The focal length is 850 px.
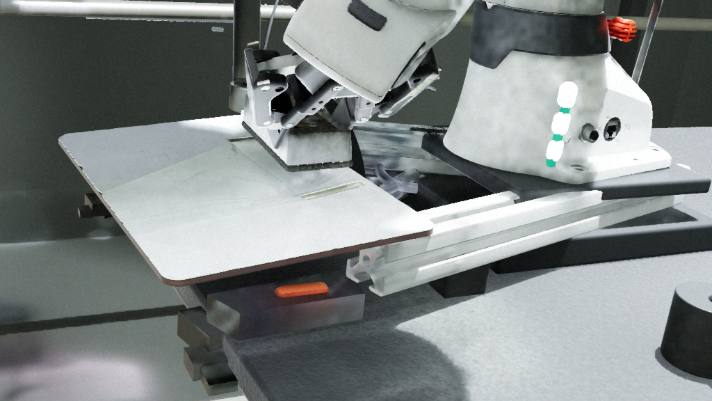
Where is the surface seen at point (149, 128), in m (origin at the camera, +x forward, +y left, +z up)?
(0.779, 0.188, 0.066)

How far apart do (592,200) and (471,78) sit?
157 millimetres

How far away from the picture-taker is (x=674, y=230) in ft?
2.618

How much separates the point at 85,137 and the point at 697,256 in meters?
0.577

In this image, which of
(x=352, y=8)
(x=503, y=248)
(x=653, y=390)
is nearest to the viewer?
(x=352, y=8)

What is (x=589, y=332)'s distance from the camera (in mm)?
643

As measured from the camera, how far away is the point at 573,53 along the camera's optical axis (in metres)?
0.740

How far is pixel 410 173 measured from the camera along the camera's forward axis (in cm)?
84.6

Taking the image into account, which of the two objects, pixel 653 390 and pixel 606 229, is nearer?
pixel 653 390

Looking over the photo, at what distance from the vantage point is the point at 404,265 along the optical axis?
2.035 ft

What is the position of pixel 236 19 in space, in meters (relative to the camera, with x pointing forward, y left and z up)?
(0.907, 0.127, 0.192)

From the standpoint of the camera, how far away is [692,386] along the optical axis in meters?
0.582

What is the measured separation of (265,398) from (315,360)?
0.171 feet

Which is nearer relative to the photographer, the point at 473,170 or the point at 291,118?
the point at 291,118

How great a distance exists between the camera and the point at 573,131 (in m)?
0.762

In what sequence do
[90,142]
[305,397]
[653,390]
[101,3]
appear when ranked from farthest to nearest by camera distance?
[101,3] > [90,142] > [653,390] > [305,397]

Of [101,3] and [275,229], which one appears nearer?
[275,229]

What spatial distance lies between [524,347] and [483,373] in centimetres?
5.4

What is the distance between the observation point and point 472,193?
2.728 ft

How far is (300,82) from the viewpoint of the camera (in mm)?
592

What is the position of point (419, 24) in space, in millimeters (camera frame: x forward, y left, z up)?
(458, -34, 94)

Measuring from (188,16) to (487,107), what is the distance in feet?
2.981

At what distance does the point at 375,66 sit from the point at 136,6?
1.148 meters
